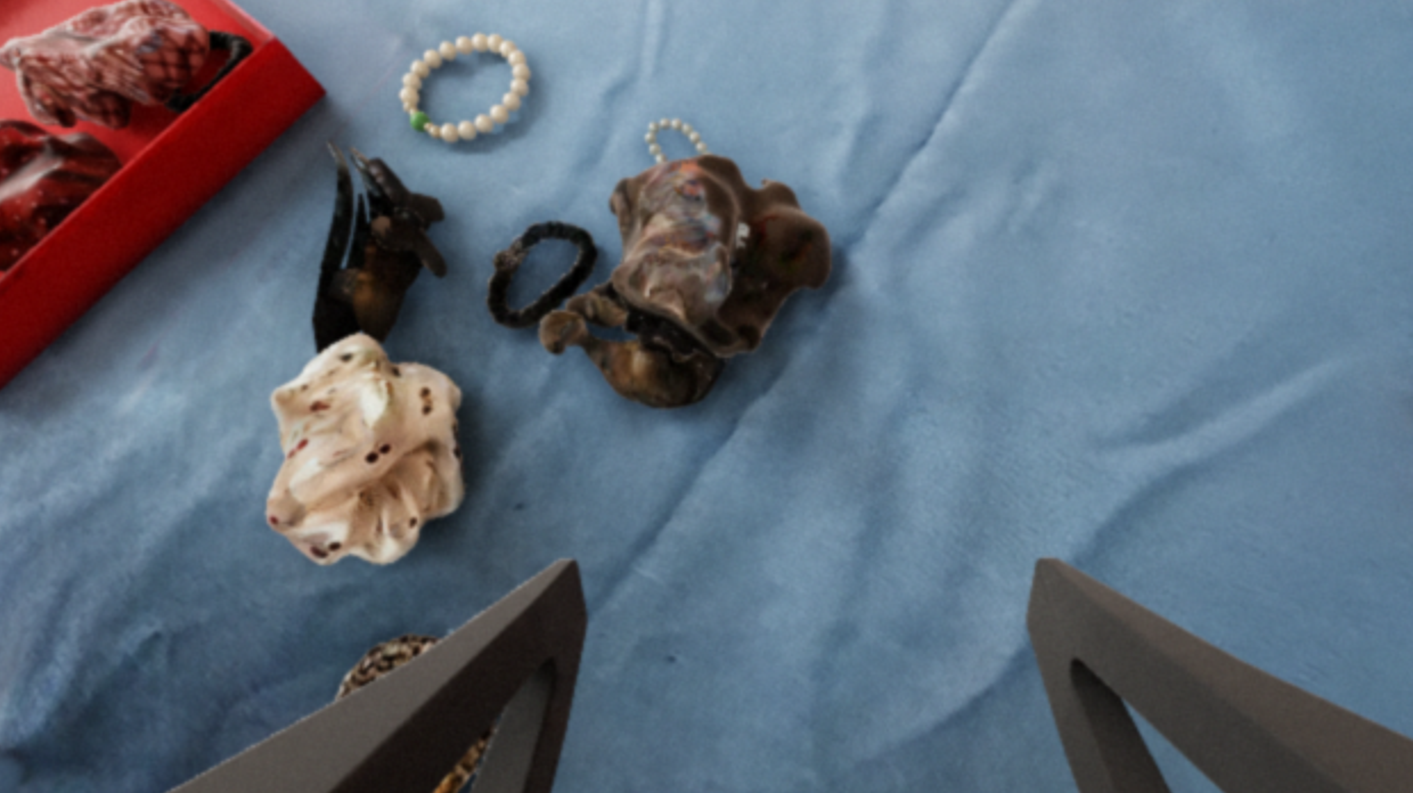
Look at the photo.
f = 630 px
Question: Does a 10 cm opening suffice to grasp the black hair tie at [520, 249] across its width? Reply YES or NO.
Answer: YES

Question: As seen in the photo, which lies farther from the camera: the dark hair clip at [377, 265] or the dark scrunchie at [707, 263]?
Answer: the dark hair clip

Question: Estimate, in the real 3D scene, the distance from the cream spotted scrunchie at [349, 429] to the dark scrunchie at [707, 263].
Answer: 14.1 cm

